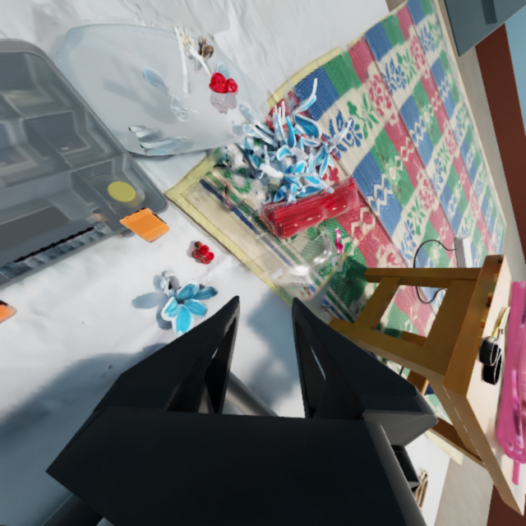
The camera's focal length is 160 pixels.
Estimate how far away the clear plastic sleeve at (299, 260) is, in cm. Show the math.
True size ≈ 12.5 cm
Edge pixels: (298, 237), (302, 285)
Size in the image = √((302 - 298)² + (285 - 237)²) = 48 px
Depth = focal length · true size / size in the image = 160 · 12.5 / 48 = 41.7 cm
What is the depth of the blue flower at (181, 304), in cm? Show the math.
True size ≈ 8.5 cm
Edge pixels: (172, 327), (191, 280)
Size in the image = √((191 - 172)² + (327 - 280)²) = 51 px
Depth = focal length · true size / size in the image = 160 · 8.5 / 51 = 26.7 cm
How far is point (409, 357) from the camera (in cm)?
28.2
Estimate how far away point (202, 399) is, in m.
0.057
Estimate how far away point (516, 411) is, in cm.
24.2
